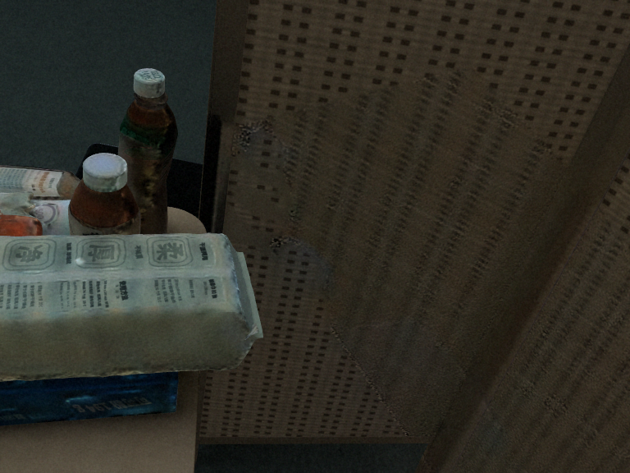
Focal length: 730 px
Query: Can you tell me which is farther away, point x=622, y=213 or the white tissue pack at pixel x=48, y=322?
Result: In terms of distance to the camera, between point x=622, y=213 and the white tissue pack at pixel x=48, y=322 the larger belongs to point x=622, y=213.
Query: Say which is more distant from the camera: point x=328, y=253 or point x=604, y=118.
Result: In terms of distance to the camera, between point x=328, y=253 and point x=604, y=118 the larger belongs to point x=328, y=253.
Query: Determine the distance from point x=622, y=213 to the white tissue pack at pixel x=48, y=322. (Unit: cm)
Result: The direct distance between point x=622, y=213 and the white tissue pack at pixel x=48, y=322 works out to 76.0 centimetres.
Query: Estimate depth: point x=349, y=185. (Unit: cm)
Result: Along the camera's viewing axis, point x=349, y=185 is 102.4 centimetres out.
Query: Which is the far one, point x=139, y=424 or point x=544, y=119?
Result: As for point x=139, y=424 and point x=544, y=119, the farther away is point x=544, y=119.
Query: Estimate, in the real 3D scene, the distance from point x=600, y=342 to point x=139, y=424. (Unit: cm)
Result: Measured point to point, point x=600, y=342 and point x=139, y=424 are 72.2 centimetres apart.
